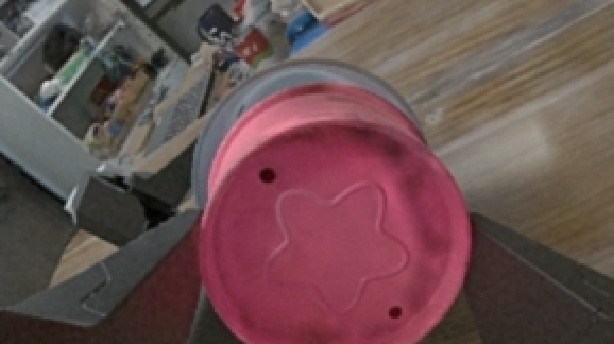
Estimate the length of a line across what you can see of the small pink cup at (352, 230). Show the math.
True size ≈ 5.8 cm
Endpoints: (206, 204), (469, 252)
Size in pixels = sqrt((469 - 206)^2 + (252 - 204)^2) = 267 px
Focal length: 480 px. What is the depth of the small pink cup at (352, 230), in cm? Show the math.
Distance = focal length * true size / size in pixels = 480 * 5.8 / 267 = 10.4 cm
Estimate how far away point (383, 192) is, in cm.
10.1
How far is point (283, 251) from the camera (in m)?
0.104
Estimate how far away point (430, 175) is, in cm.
10.0
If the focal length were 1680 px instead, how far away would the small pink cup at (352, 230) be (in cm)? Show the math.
Distance = focal length * true size / size in pixels = 1680 * 5.8 / 267 = 36.5 cm
